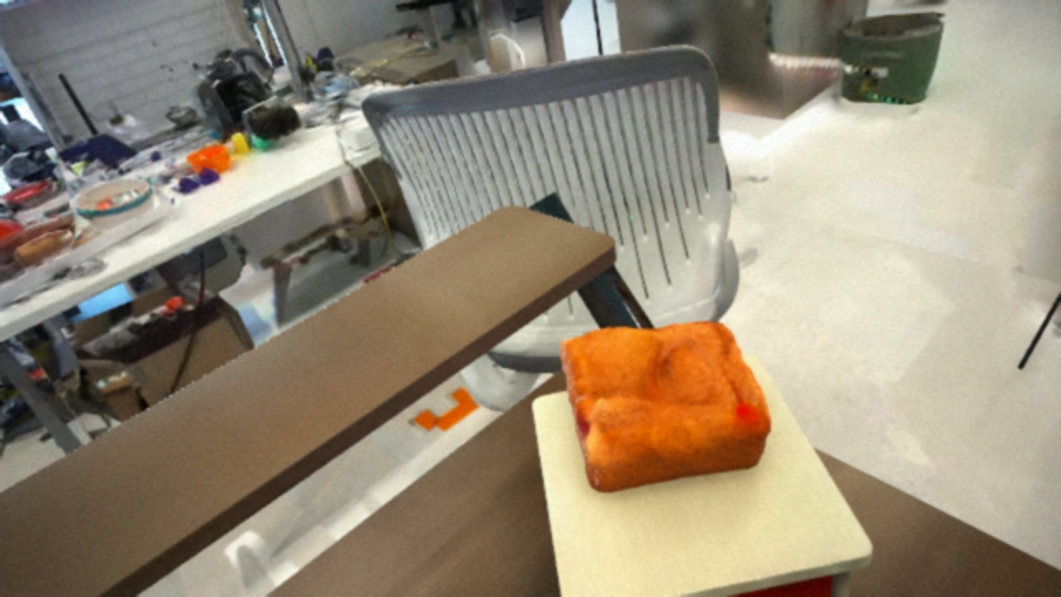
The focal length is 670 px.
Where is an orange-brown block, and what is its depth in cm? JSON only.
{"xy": [705, 398], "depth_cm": 34.0}
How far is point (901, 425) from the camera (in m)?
1.372
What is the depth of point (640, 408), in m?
0.345
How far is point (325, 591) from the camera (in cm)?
47.6
